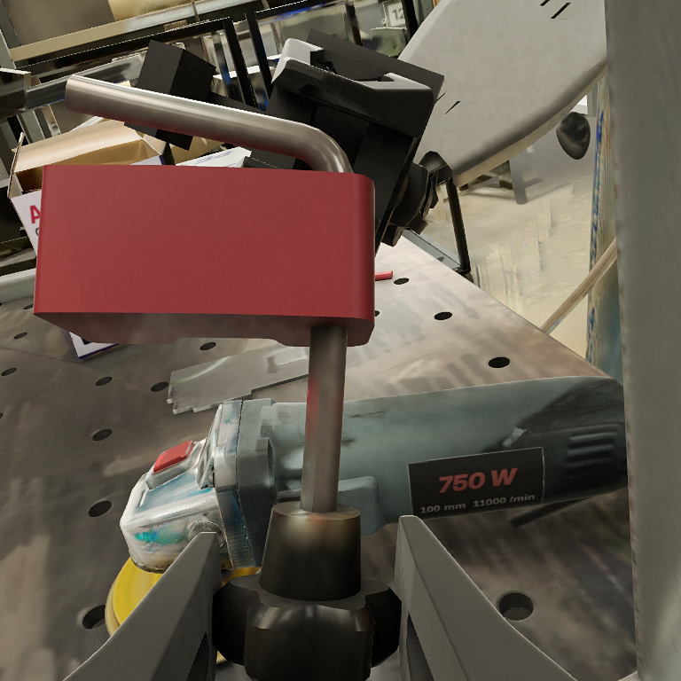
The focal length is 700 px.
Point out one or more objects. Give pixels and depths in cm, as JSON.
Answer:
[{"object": "hose", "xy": [567, 303], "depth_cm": 86.1}, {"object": "red small clamp", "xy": [207, 258], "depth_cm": 9.8}]

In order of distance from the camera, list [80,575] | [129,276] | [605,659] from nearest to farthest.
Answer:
[129,276] → [605,659] → [80,575]

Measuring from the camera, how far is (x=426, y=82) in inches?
12.28

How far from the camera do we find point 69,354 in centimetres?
72.1

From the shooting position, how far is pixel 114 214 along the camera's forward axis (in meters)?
0.10

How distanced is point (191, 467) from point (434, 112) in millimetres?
233

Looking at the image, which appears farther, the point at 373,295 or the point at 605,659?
the point at 605,659

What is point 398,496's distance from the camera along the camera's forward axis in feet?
1.03

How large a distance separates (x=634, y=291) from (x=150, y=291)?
0.13 m

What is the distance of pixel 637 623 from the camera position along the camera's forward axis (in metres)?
0.24

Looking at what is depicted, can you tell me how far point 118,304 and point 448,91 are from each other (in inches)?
13.04

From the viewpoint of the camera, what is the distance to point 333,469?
0.342 feet

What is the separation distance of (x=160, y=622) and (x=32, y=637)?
0.35m

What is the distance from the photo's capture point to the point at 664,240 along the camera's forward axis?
0.540 feet

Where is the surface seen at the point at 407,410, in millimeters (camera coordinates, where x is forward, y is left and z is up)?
(326, -31, -33)

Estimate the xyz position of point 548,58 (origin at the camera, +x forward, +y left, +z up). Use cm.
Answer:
(37.5, -11.2, 15.2)

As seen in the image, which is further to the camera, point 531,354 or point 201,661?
point 531,354

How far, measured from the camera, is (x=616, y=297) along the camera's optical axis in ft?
2.88
